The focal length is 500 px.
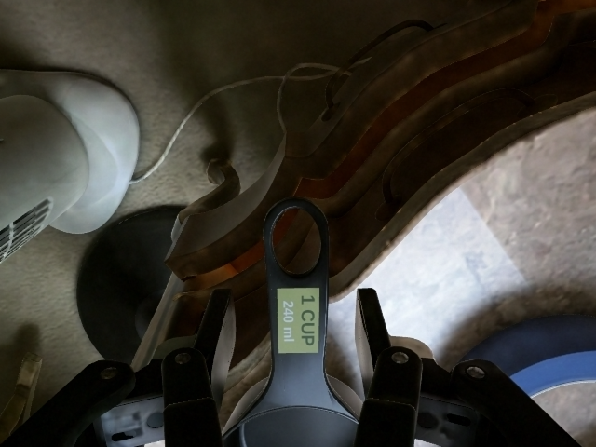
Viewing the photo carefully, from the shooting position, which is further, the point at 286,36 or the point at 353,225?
the point at 286,36

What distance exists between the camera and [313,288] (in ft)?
0.573

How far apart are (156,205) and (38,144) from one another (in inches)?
9.08

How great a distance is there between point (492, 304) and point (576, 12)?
0.616 ft

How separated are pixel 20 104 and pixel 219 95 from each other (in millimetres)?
255

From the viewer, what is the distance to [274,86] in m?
0.715

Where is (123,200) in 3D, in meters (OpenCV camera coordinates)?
(-0.274, -0.036, 0.780)

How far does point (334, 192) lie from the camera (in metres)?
0.423

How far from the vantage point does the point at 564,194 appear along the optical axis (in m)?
0.195

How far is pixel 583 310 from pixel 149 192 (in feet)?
2.191

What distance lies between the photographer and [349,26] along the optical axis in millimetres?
686

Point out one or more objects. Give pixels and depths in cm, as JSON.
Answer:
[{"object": "black measuring cup", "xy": [302, 394], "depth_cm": 18.7}]

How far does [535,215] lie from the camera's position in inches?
7.83

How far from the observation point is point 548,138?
0.613 ft

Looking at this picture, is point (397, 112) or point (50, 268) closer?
point (397, 112)

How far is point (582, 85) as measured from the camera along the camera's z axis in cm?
26.1

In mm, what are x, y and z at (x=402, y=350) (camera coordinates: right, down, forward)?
(29, 35, 136)

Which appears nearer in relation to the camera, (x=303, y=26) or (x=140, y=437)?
(x=140, y=437)
